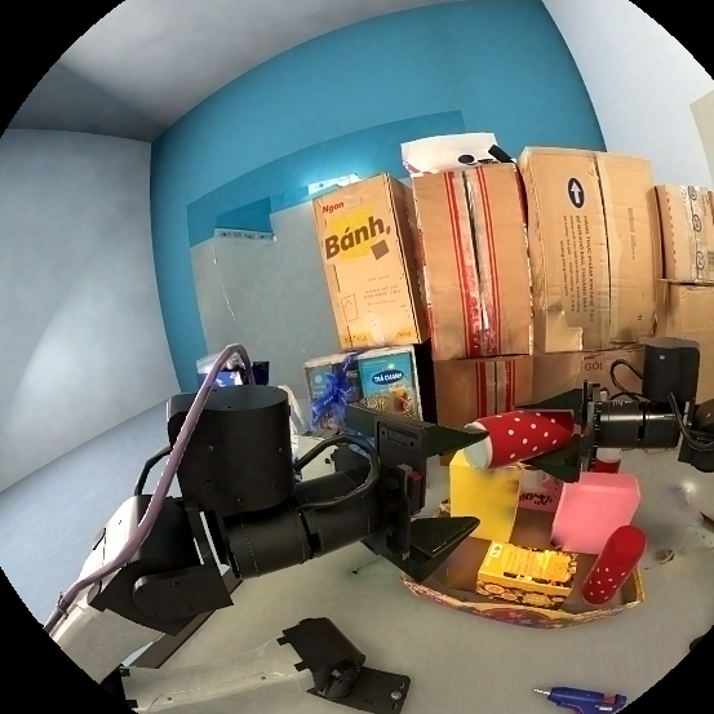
[INFO] the orange flower box @ (557, 575) range from camera: 24.5 cm
[INFO] the surface at (594, 577) camera range: 22.4 cm
[INFO] the surface at (428, 563) z-depth: 19.4 cm
